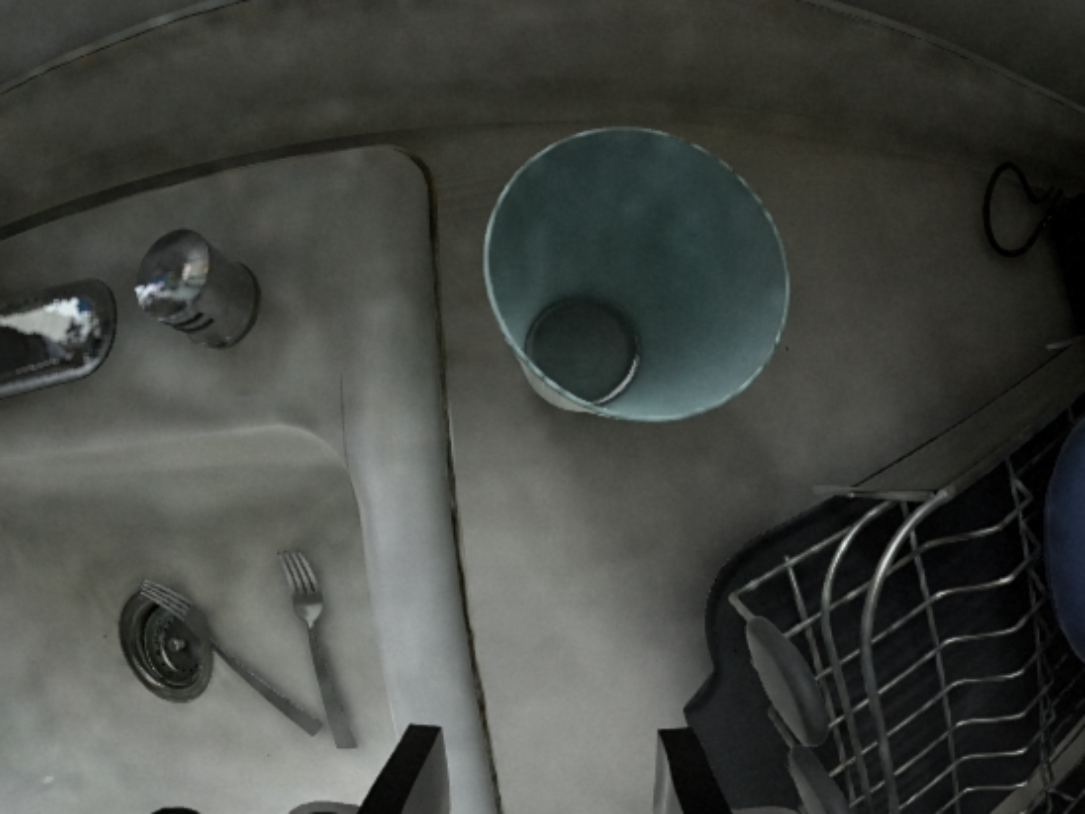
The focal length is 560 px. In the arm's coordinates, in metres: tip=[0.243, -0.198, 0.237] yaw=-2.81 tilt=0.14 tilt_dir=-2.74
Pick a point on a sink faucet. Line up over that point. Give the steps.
Sink faucet: pixel (20, 349)
Going straight down, the gripper lands at: (516, 593)
Error right in the picture: about -0.295 m
Error up in the picture: about 0.117 m
Picture right, in the arm's axes = (cos(yaw), sin(yaw)) = (cos(-2.81), sin(-2.81)) = (-0.946, -0.326)
Picture up, in the arm's axes = (-sin(yaw), cos(yaw)) = (0.326, -0.946)
Move = error right * picture right + error up * picture up = -0.295 * (-0.946, -0.326) + 0.117 * (0.326, -0.946) = (0.317, -0.015) m
New position = tip + move = (0.243, -0.198) + (0.317, -0.015) = (0.560, -0.213) m
Length of the move = sqrt(0.317^2 + (-0.015)^2) = 0.317 m
Lined up before the move (within 0.02 m)? 0.317 >= 0.02, so no
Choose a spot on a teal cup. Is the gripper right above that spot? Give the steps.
Teal cup: pixel (648, 327)
Going straight down, the gripper lands at: (516, 593)
Error right in the picture: about 0.060 m
Error up in the picture: about 0.125 m
Picture right, in the arm's axes = (cos(yaw), sin(yaw)) = (cos(-2.81), sin(-2.81)) = (-0.946, -0.326)
Picture up, in the arm's axes = (-sin(yaw), cos(yaw)) = (0.326, -0.946)
Move = error right * picture right + error up * picture up = 0.060 * (-0.946, -0.326) + 0.125 * (0.326, -0.946) = (-0.016, -0.138) m
New position = tip + move = (0.243, -0.198) + (-0.016, -0.138) = (0.227, -0.336) m
Length of the move = sqrt((-0.016)^2 + (-0.138)^2) = 0.139 m
Lined up (within 0.02 m)? 0.139 >= 0.02, so no
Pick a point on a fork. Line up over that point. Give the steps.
Fork: pixel (307, 723)
Going straight down, the gripper lands at: (516, 593)
Error right in the picture: about -0.179 m
Error up in the picture: about -0.170 m
Picture right, in the arm's axes = (cos(yaw), sin(yaw)) = (cos(-2.81), sin(-2.81)) = (-0.946, -0.326)
Picture up, in the arm's axes = (-sin(yaw), cos(yaw)) = (0.326, -0.946)
Move = error right * picture right + error up * picture up = -0.179 * (-0.946, -0.326) + (-0.170) * (0.326, -0.946) = (0.114, 0.219) m
New position = tip + move = (0.243, -0.198) + (0.114, 0.219) = (0.357, 0.021) m
Length of the move = sqrt(0.114^2 + 0.219^2) = 0.247 m
Lined up before the move (within 0.02 m)? 0.247 >= 0.02, so no
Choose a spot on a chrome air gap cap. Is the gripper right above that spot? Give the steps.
Chrome air gap cap: pixel (220, 309)
Going straight down, the gripper lands at: (516, 593)
Error right in the picture: about -0.137 m
Error up in the picture: about 0.128 m
Picture right, in the arm's axes = (cos(yaw), sin(yaw)) = (cos(-2.81), sin(-2.81)) = (-0.946, -0.326)
Picture up, in the arm's axes = (-sin(yaw), cos(yaw)) = (0.326, -0.946)
Move = error right * picture right + error up * picture up = -0.137 * (-0.946, -0.326) + 0.128 * (0.326, -0.946) = (0.171, -0.076) m
New position = tip + move = (0.243, -0.198) + (0.171, -0.076) = (0.414, -0.274) m
Length of the move = sqrt(0.171^2 + (-0.076)^2) = 0.187 m
Lined up (within 0.02 m)? 0.187 >= 0.02, so no
